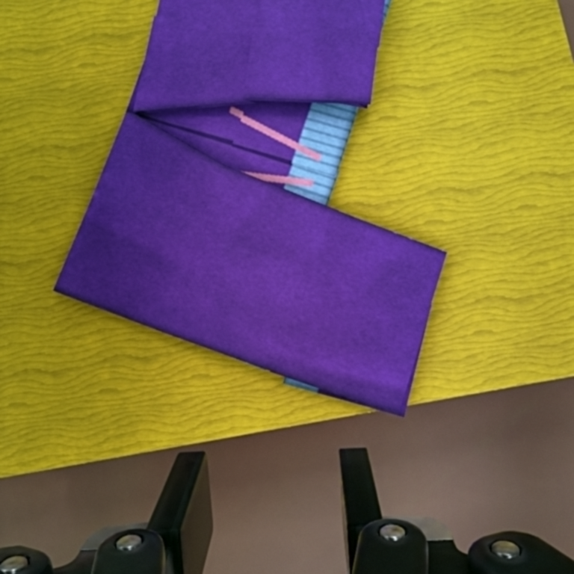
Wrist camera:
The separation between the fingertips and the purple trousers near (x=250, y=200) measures 0.310m.
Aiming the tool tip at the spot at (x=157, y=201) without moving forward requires 0.100m left and 0.061m up.
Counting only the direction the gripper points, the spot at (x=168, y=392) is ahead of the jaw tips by 0.272m.
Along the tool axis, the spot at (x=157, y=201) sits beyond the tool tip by 0.304m.
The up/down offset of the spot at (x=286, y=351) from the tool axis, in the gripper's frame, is 0.037m down.
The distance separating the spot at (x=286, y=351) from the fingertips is 0.273m.
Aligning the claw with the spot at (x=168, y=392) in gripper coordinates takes 0.089m left and 0.068m down.
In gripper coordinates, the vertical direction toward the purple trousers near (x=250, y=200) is up.
